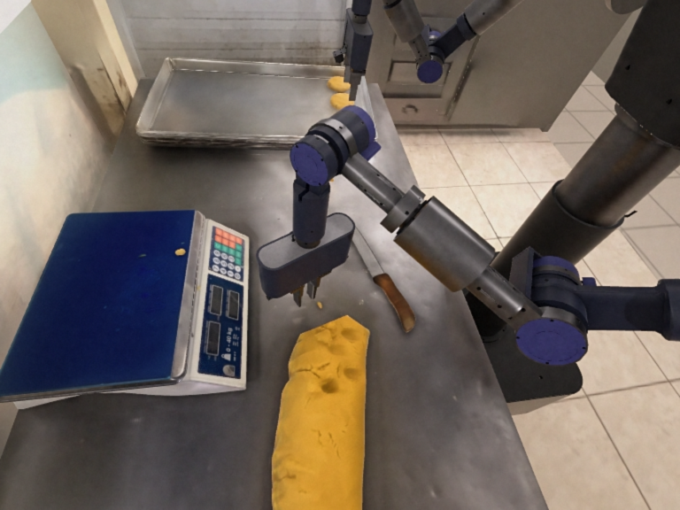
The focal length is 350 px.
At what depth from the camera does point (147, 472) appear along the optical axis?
503mm

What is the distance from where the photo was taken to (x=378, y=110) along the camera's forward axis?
1139 millimetres

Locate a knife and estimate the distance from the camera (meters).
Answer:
(404,309), 0.684 meters

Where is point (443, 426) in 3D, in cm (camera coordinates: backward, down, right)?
(-58.1, 28.8, 17.3)

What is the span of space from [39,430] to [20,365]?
130 millimetres

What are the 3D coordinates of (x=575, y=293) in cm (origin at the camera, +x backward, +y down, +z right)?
(-42.0, 4.7, 28.7)

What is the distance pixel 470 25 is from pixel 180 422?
3.623 feet

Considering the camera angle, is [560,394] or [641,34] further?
[560,394]

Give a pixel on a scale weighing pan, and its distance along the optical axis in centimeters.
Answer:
(90, 342), 49.3 centimeters

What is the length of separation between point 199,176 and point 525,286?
2.535ft

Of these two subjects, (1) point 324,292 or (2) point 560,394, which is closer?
(1) point 324,292

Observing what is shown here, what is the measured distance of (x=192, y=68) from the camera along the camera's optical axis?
1101 millimetres

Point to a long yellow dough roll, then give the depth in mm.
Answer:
(328, 415), 511 mm

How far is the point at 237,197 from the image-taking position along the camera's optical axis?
84.5cm

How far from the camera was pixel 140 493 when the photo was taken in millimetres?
488

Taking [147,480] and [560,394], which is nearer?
[147,480]

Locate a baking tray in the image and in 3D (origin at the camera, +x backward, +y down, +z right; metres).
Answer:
(204, 96), at (-1.025, -0.469, -0.403)

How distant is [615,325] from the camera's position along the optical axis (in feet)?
1.367

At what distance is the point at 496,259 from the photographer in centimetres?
100.4

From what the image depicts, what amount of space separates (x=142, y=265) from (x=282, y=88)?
2.508 feet

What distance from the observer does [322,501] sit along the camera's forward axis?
455 mm
